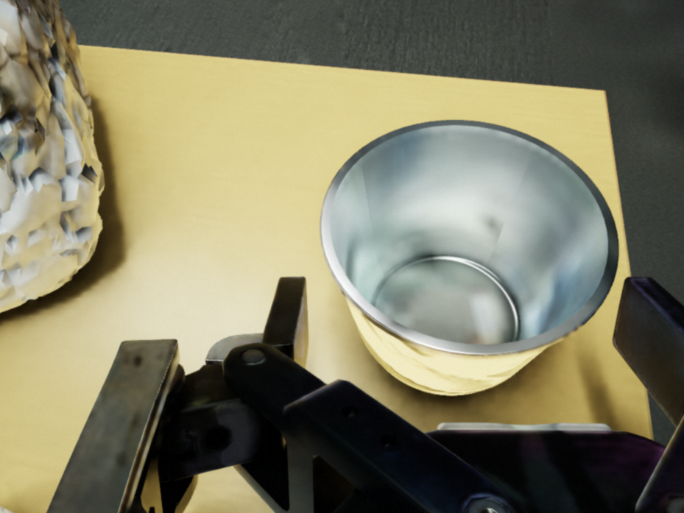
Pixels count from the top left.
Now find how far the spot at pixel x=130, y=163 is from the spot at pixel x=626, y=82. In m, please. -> 1.416 m
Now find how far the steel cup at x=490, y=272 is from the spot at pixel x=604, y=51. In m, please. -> 1.470 m
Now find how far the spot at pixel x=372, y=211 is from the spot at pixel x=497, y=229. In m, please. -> 0.046 m
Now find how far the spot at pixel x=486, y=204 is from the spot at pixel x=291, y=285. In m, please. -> 0.081 m
